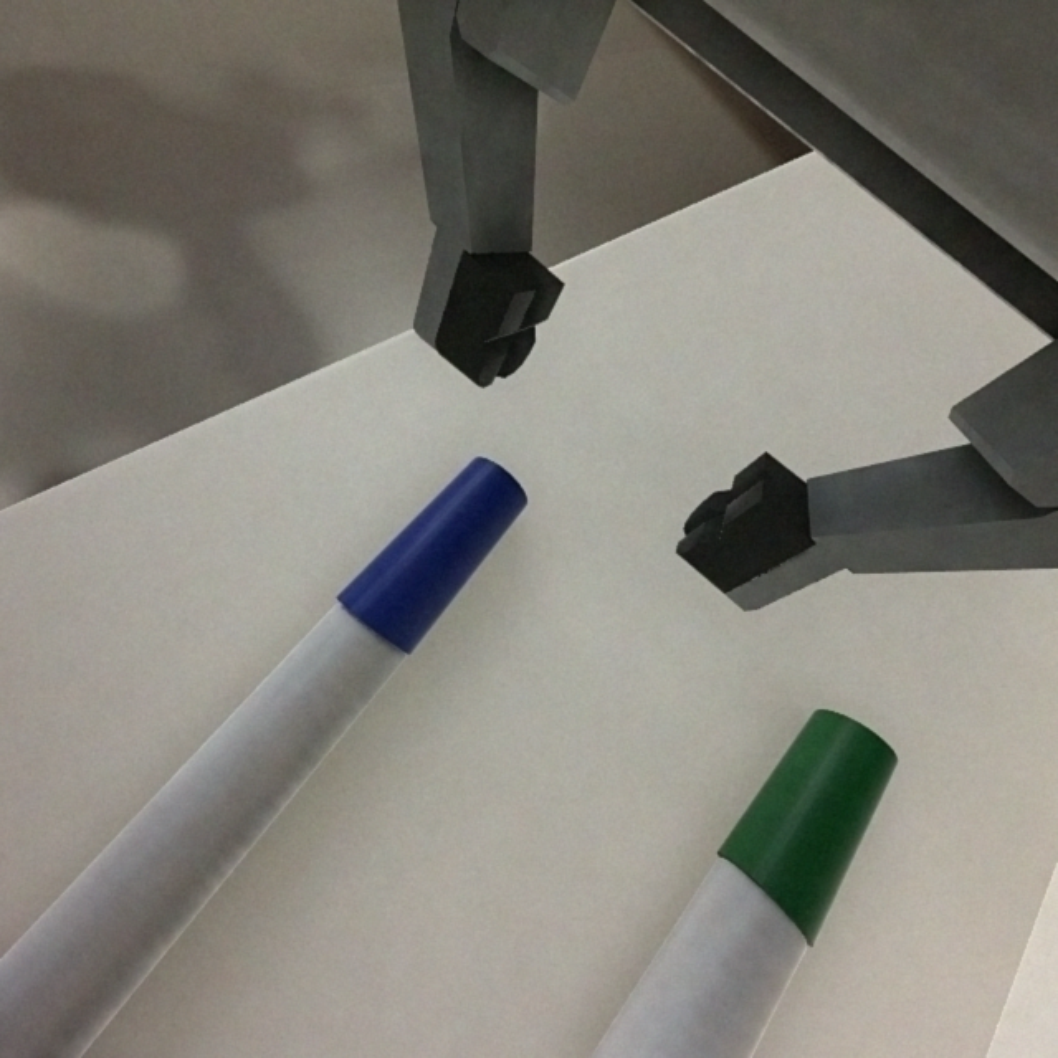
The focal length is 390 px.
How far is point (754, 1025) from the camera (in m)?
0.066
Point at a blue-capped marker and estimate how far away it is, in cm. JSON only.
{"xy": [131, 898], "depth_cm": 5.4}
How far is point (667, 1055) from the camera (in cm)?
6.4
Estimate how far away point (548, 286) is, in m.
0.062
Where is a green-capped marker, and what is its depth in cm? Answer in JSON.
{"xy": [696, 982], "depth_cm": 6.9}
